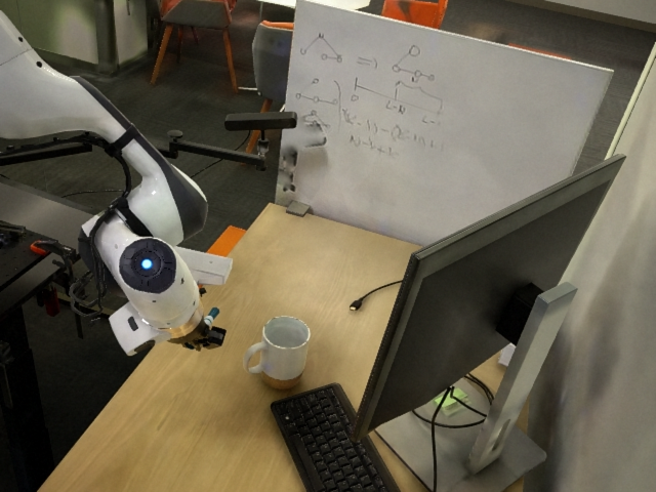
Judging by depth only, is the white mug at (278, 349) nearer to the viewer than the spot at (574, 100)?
Yes
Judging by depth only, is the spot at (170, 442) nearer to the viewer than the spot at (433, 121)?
Yes
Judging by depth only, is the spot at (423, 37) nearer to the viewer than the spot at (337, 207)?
Yes
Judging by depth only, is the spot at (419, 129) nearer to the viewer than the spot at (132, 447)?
No
